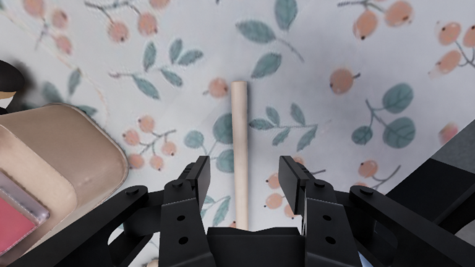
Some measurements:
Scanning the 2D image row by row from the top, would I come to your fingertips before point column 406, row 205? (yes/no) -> yes
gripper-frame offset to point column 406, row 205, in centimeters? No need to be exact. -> right by 25, then down by 11, then forward by 11
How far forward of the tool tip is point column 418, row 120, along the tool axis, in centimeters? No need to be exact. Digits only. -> 7
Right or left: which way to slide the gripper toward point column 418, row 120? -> right
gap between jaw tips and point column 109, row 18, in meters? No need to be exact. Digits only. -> 0.19
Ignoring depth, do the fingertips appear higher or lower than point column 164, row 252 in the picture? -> higher
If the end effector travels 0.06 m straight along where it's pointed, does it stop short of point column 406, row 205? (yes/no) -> yes
